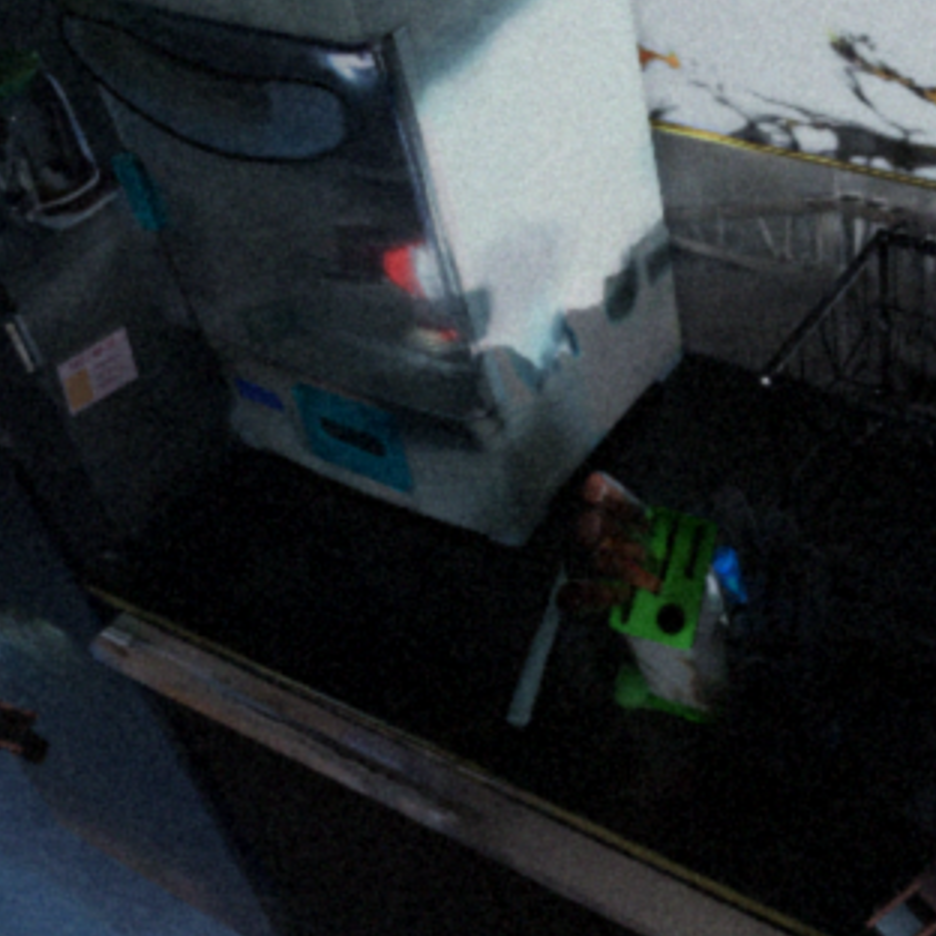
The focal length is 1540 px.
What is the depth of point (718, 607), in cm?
114.6
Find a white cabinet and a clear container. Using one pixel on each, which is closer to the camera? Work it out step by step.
White cabinet: at (325, 109), depth ≈ 122.8 cm
Clear container: at (40, 166), depth ≈ 147.2 cm
Comparison: 122.8 < 147.2
Answer: white cabinet
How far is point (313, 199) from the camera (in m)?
1.324
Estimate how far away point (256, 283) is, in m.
1.459
